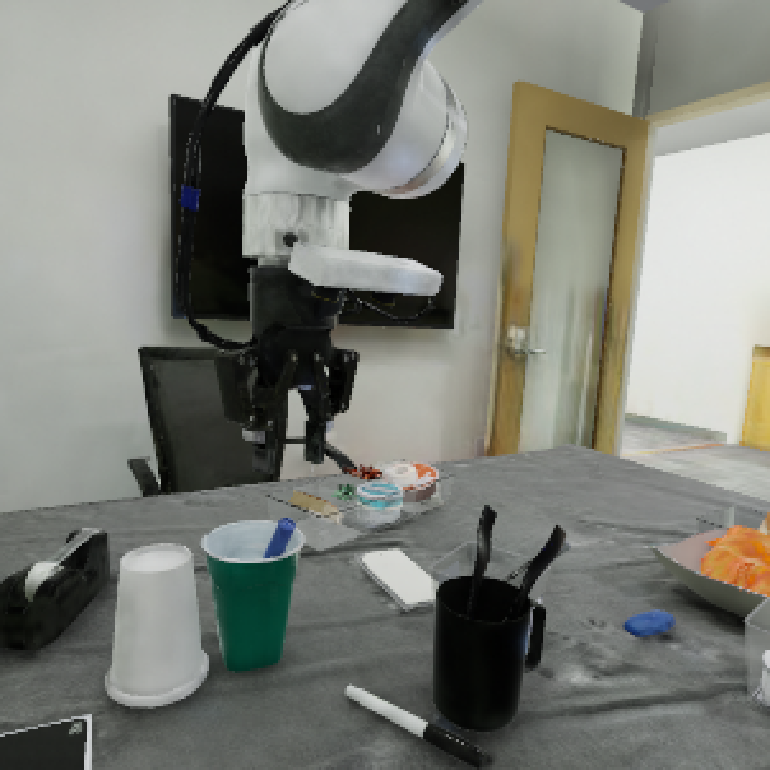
Operator: Can you tell how far the black tape dispenser is from the camera? Answer in a sentence.
Robot: It's 0.584 meters away.
Operator: What's the camera depth reading for the green cup @ <261, 618>? Tell me briefly.
Robot: 0.536 meters from the camera.
Operator: Find the true width of the white cup @ <174, 651>. Answer in a sentence.
Robot: I'd estimate 0.074 meters.
Operator: Estimate the camera's range to the black mug @ <465, 694>. Tell me briefly.
Robot: About 0.474 meters.
Operator: What's the z-distance of the white cup @ <174, 651> from the camera? Answer in a sentence.
Robot: The camera is 0.502 meters from the white cup @ <174, 651>.
